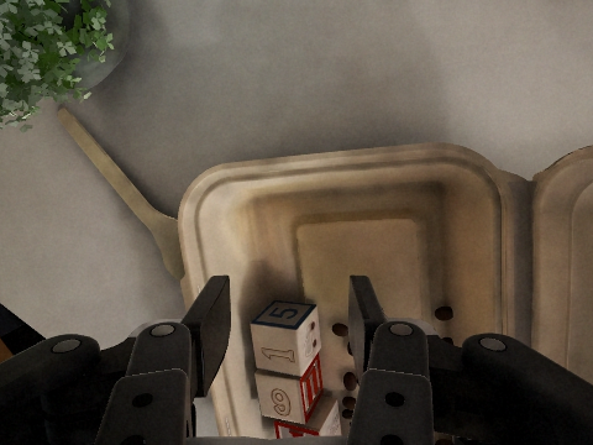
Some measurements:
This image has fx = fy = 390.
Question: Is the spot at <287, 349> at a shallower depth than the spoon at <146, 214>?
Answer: yes

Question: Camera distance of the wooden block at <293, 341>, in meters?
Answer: ~0.212 m

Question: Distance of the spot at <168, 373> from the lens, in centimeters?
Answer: ~6.8 cm

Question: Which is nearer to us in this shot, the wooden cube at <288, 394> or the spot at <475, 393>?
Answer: the spot at <475, 393>

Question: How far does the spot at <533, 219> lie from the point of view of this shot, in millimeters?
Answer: ~155 mm

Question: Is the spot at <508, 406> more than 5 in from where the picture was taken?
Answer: no

